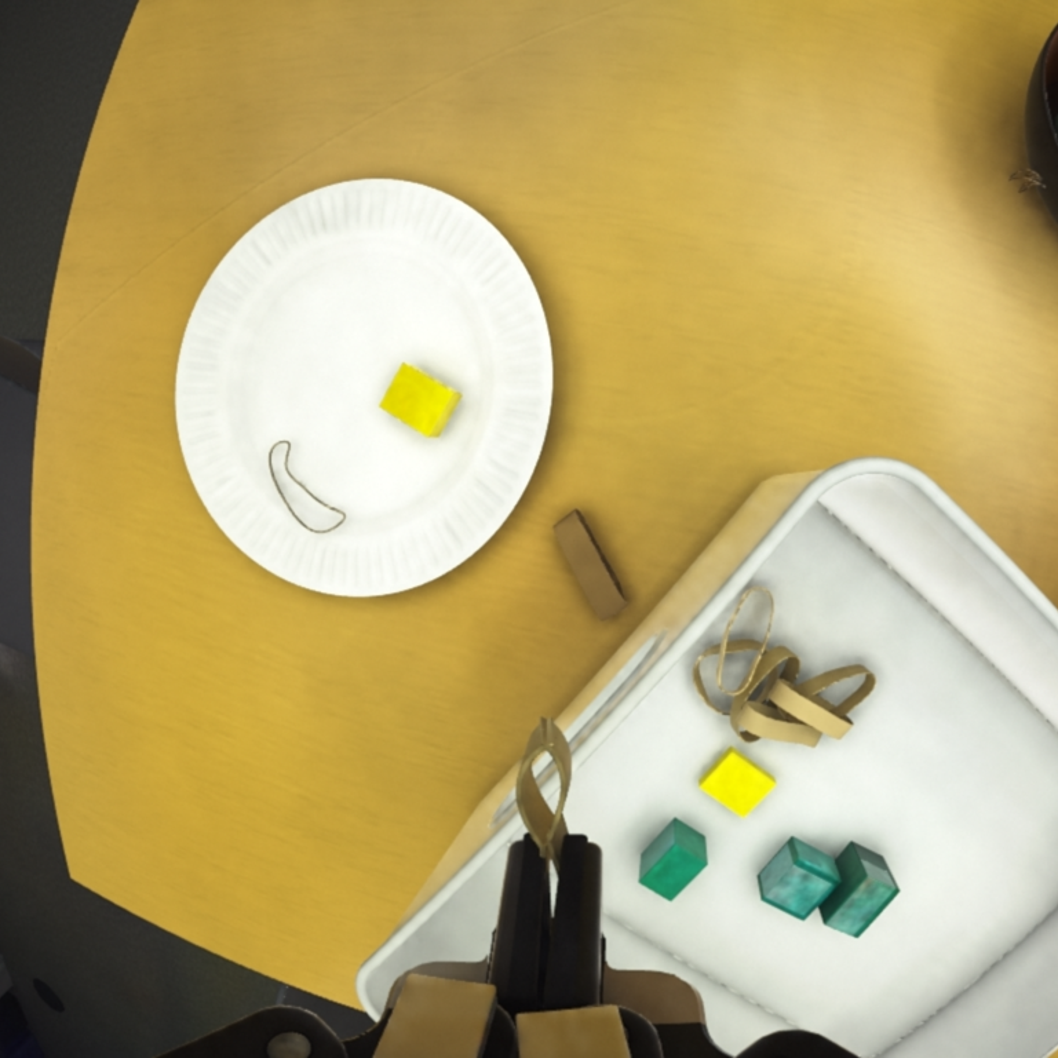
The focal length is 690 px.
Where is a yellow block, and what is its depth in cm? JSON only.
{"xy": [734, 773], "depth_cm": 34.9}
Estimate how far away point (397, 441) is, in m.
0.355
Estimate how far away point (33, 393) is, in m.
0.497
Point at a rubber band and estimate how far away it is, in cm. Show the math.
Pixel: (573, 548)
Edges: (564, 517), (615, 613)
Size in pixels = √((615 - 564)² + (613 - 517)²) = 109 px
Real size ≈ 5.5 cm
Distance from the camera = focal length × real size / size in pixels = 690 × 5.5 / 109 = 34.8 cm
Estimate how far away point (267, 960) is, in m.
0.417
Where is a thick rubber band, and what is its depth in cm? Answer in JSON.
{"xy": [820, 718], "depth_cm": 32.0}
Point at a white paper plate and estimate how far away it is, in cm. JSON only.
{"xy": [298, 292], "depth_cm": 35.0}
